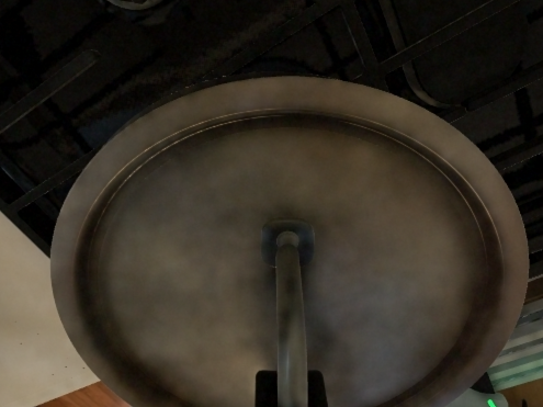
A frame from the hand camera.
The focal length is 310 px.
farther object (the spot at [464, 381] | the spot at [259, 396]) = The spot at [464, 381]
distant one of the spot at [67, 247], the spot at [168, 363] = The spot at [168, 363]
the beige pot lid @ [271, 215] depth estimate = 10.9 cm
